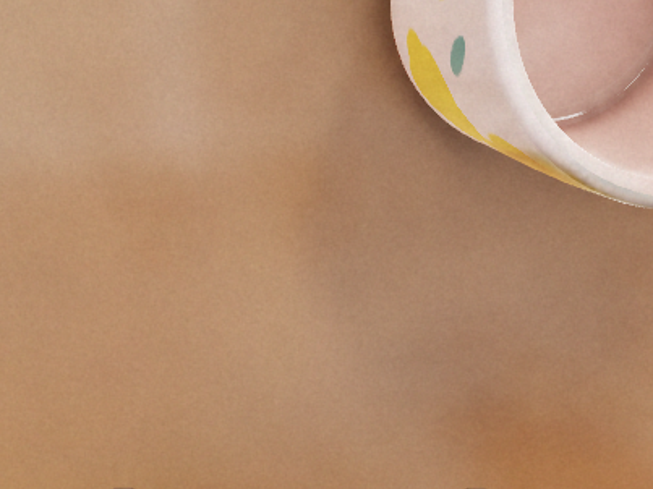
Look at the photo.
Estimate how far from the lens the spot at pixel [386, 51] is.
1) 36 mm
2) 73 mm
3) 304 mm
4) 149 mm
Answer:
3
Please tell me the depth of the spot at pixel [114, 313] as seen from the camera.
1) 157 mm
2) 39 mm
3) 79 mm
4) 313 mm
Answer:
4
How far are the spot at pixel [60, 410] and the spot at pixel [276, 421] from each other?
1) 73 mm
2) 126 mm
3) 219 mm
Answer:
1
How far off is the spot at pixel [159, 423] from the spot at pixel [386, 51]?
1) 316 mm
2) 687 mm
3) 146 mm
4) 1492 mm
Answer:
3
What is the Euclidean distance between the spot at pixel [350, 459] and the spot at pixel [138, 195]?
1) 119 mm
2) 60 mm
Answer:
1
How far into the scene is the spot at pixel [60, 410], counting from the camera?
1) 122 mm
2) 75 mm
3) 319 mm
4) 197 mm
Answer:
3
